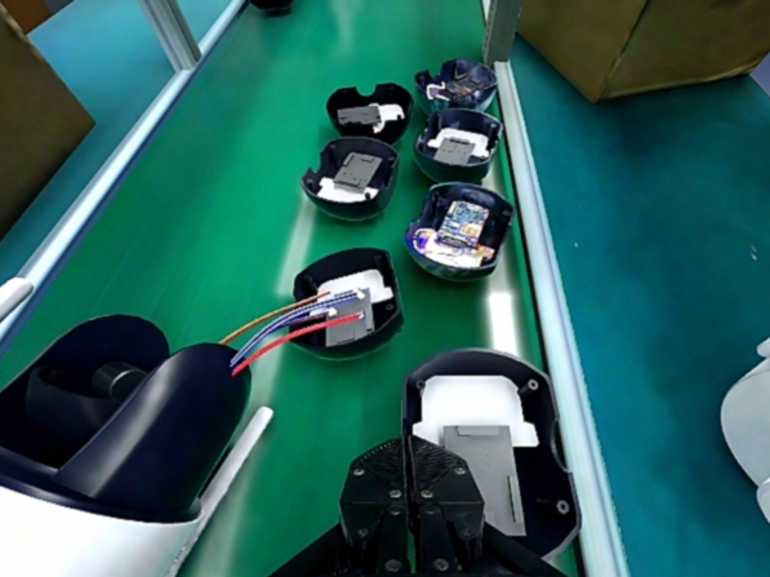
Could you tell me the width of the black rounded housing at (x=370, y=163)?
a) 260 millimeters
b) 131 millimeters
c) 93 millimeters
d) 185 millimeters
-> c
